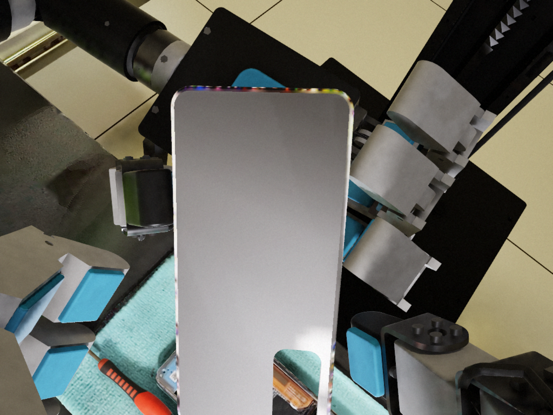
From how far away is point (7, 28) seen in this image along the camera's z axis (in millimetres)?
316

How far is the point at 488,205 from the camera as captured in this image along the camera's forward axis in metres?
0.917

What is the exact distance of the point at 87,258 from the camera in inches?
6.64

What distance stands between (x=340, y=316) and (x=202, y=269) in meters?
0.610

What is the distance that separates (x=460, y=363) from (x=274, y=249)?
3.31 inches

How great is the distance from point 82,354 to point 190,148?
0.090 m

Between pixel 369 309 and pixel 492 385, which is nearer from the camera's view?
pixel 492 385

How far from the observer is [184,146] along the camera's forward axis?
0.185 m

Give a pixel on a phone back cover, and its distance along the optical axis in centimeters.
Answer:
(241, 298), 19.8 centimeters

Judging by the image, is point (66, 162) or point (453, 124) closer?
point (453, 124)

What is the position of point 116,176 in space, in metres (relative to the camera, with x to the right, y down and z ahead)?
(-0.075, -0.014, 0.215)

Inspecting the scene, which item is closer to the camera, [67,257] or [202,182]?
[67,257]

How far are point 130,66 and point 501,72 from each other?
0.513m

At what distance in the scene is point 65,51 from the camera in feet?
2.420

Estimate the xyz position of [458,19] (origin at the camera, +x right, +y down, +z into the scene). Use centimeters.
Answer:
(23.2, -23.9, 58.4)

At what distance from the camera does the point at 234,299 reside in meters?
0.198

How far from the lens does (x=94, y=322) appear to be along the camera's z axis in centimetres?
35.6

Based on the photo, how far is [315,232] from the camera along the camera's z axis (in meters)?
0.187
